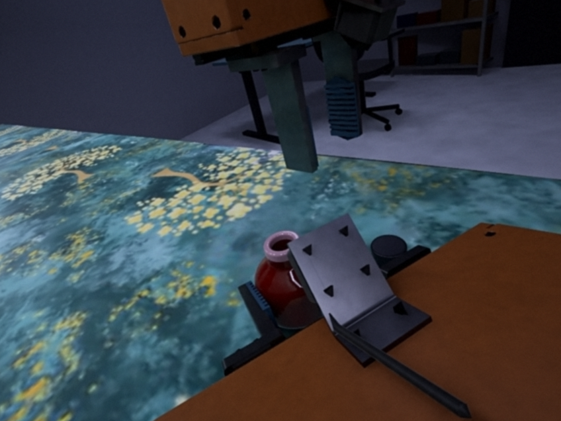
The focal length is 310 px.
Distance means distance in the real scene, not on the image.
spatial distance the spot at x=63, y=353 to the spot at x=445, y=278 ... 10.1 inches
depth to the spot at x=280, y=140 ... 8.1 inches
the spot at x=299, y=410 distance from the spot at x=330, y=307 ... 1.3 inches
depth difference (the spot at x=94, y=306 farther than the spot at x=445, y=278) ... 5.8 inches
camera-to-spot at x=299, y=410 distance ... 3.5 inches
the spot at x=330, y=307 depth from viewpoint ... 4.3 inches
